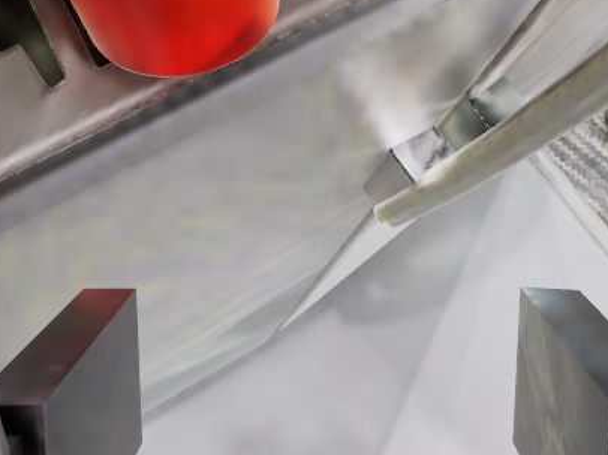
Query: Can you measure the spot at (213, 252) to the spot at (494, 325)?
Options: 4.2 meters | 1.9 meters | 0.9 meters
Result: 0.9 meters
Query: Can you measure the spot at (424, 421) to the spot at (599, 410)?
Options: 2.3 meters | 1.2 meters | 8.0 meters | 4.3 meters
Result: 1.2 meters
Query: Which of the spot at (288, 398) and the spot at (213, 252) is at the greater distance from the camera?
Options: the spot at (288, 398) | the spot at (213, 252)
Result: the spot at (288, 398)
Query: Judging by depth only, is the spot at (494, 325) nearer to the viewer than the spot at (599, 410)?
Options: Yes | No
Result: No
